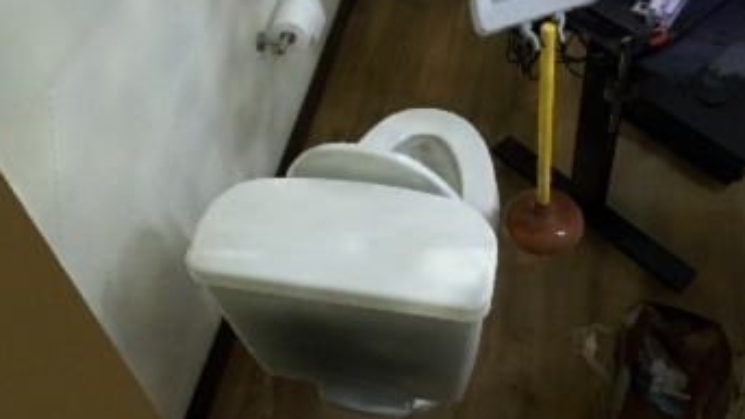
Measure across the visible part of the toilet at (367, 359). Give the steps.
Real span ≈ 40.1 cm
Opposite edges: (245, 344), (470, 373)
Span in the image = √((470 − 245)² + (373 − 344)²) = 227 px
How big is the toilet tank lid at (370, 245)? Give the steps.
Real span ≈ 48.1 cm
Opposite edges: (200, 221), (496, 263)
Span in the image = √((496 − 200)² + (263 − 221)²) = 299 px
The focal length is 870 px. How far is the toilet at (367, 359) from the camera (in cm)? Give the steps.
Distance = focal length × real span / span in the image = 870 × 40.1 / 227 = 153.7 cm
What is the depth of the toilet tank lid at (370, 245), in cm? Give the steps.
Distance = focal length × real span / span in the image = 870 × 48.1 / 299 = 140.0 cm
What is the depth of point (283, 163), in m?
2.476
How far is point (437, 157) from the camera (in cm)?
207.3
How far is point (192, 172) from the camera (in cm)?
189.0
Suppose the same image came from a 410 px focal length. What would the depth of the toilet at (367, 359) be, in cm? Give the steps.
Distance = focal length × real span / span in the image = 410 × 40.1 / 227 = 72.4 cm
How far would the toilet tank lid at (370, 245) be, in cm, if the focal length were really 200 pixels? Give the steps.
Distance = focal length × real span / span in the image = 200 × 48.1 / 299 = 32.2 cm
